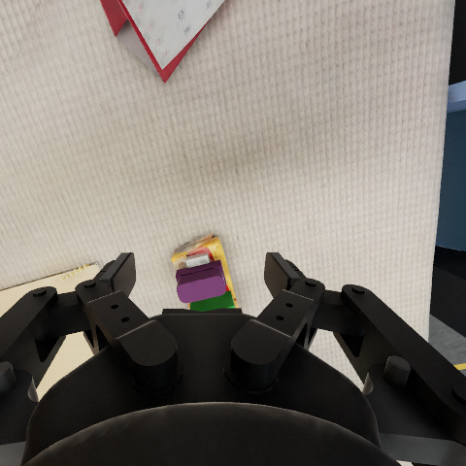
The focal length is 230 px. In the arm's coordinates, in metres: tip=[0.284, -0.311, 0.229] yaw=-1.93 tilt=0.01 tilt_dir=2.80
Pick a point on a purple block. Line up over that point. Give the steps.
Purple block: at (196, 287)
Going straight down, the gripper lands at: (199, 208)
Gap right in the picture ~ -0.003 m
Gap up in the picture ~ -0.084 m
Picture right, in the arm's axes = (cos(yaw), sin(yaw)) = (cos(-1.93), sin(-1.93)) = (-0.352, -0.936)
Picture up, in the arm's axes = (-sin(yaw), cos(yaw)) = (0.936, -0.352)
Move = gap right * picture right + gap up * picture up = -0.003 * (-0.352, -0.936) + (-0.084) * (0.936, -0.352) = (-0.078, 0.032) m
New position = tip + move = (0.284, -0.311) + (-0.078, 0.032) = (0.206, -0.279) m
Distance to move = sqrt((-0.078)**2 + 0.032**2) = 0.084 m
Already lined up (within 0.02 m)? 0.084 >= 0.02, so no
